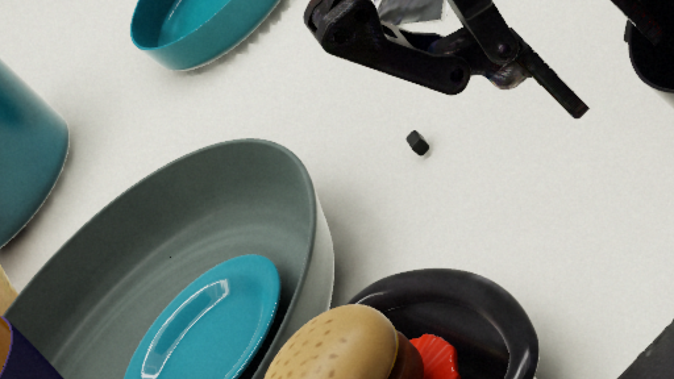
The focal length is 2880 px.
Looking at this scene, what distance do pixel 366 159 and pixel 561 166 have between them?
0.147 metres

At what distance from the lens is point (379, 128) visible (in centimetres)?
135.1

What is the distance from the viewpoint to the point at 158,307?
1381mm

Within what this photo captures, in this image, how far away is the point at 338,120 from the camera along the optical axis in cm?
138.5

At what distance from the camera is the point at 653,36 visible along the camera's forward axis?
1.039m

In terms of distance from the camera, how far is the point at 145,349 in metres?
1.341

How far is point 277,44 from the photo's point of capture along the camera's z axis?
148.4cm

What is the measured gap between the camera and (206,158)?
4.532ft

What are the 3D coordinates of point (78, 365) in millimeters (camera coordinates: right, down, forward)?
(-126, 86, 1402)

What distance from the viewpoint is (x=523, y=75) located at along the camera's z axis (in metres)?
1.035

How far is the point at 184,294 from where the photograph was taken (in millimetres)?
1347

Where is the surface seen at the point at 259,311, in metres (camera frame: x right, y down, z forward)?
(-0.035, 0.055, 1.302)

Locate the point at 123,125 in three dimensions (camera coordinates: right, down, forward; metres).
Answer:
(-0.115, -0.034, 1.555)
